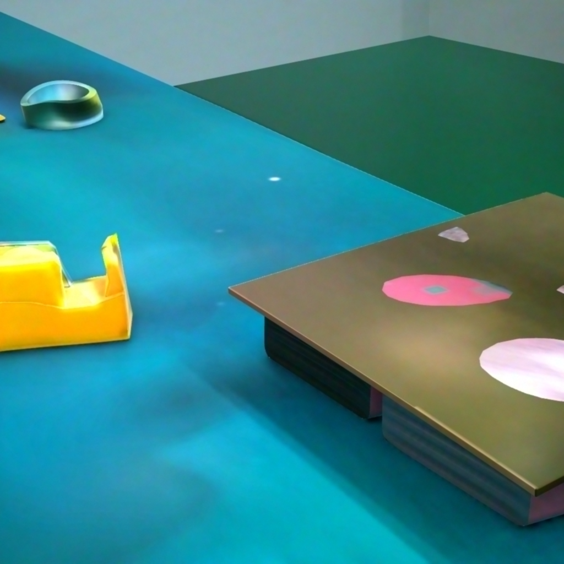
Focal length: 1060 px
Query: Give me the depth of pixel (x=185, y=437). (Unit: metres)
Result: 0.774
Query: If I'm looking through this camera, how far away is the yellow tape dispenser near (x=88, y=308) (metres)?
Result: 0.898
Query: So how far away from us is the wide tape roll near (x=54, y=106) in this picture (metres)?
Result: 1.526
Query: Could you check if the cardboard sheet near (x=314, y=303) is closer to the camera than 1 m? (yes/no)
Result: yes
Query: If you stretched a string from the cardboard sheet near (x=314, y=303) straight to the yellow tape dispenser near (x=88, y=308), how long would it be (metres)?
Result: 0.213
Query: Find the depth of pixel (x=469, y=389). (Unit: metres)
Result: 0.674
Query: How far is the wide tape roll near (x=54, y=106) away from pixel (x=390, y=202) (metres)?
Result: 0.576
